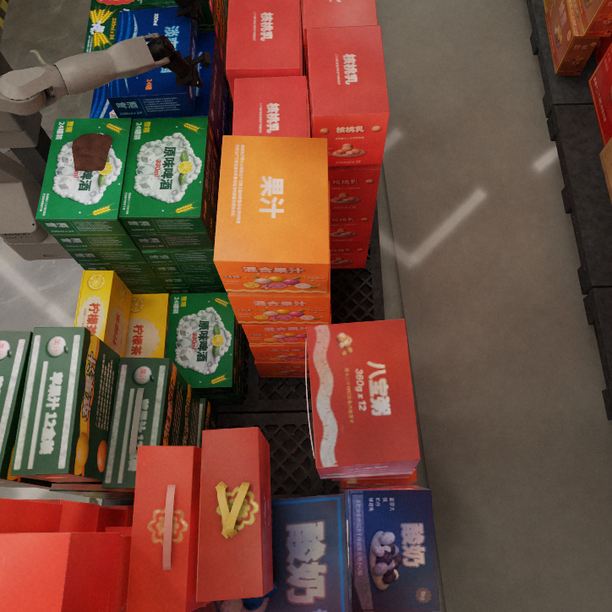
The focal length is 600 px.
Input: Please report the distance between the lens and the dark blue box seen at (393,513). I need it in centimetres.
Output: 174
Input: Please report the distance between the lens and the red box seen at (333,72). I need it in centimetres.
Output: 191
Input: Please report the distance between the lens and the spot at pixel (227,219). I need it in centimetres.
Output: 163
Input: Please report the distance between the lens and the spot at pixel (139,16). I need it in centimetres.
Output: 214
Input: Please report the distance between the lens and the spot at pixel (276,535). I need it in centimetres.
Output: 178
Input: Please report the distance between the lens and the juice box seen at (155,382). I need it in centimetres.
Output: 185
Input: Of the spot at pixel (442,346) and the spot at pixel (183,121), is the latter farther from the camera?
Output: no
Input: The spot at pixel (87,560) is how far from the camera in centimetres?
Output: 124
